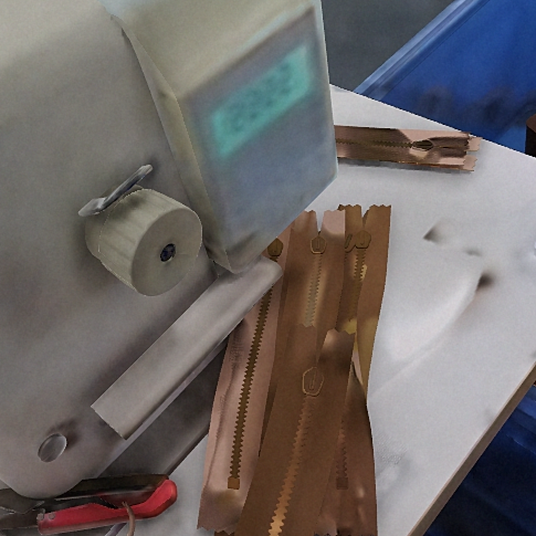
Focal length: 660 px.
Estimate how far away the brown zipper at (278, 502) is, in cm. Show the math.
Real size ≈ 3.1 cm
Opposite edges: (247, 493), (319, 514)
Apparent size = √((319 - 247)² + (514 - 493)²) = 75 px
Depth = focal length · real size / apparent size = 660 · 3.1 / 75 = 27.3 cm
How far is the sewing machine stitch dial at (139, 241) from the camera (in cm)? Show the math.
Real size ≈ 3.6 cm
Opposite edges: (116, 277), (169, 197)
Apparent size = √((169 - 116)² + (277 - 197)²) = 96 px
Depth = focal length · real size / apparent size = 660 · 3.6 / 96 = 24.8 cm
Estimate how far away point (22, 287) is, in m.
0.249
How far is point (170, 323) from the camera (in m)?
0.329
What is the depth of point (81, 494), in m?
0.338
